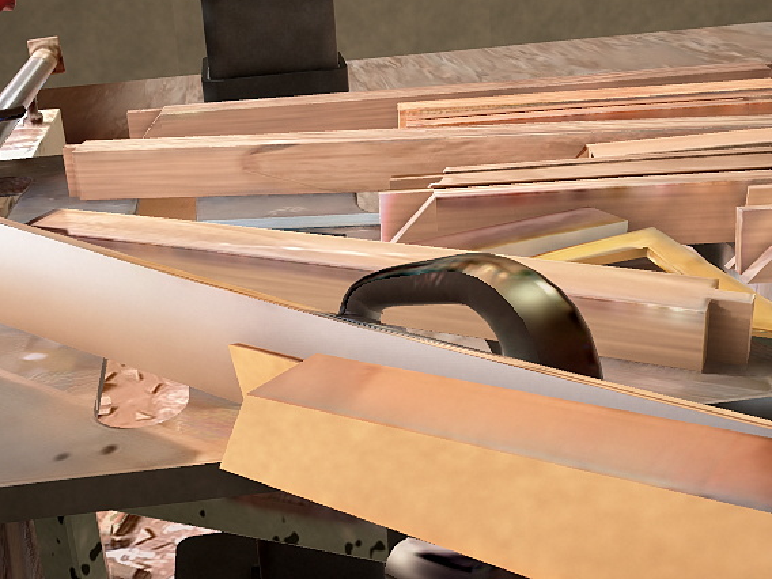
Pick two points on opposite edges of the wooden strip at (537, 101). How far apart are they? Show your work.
Actual span ~ 26.8 cm
Opposite edges: (398, 116), (765, 78)
Span in pixels = sqrt((765 - 398)**2 + (116 - 78)**2) = 369 px
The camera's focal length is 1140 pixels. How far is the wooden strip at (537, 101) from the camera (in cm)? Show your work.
Distance = focal length * actual span / span in pixels = 1140 * 26.8 / 369 = 82.8 cm
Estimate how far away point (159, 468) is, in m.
0.450
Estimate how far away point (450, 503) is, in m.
0.375
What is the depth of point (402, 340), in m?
0.421
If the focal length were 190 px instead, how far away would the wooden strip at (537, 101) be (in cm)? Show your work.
Distance = focal length * actual span / span in pixels = 190 * 26.8 / 369 = 13.8 cm
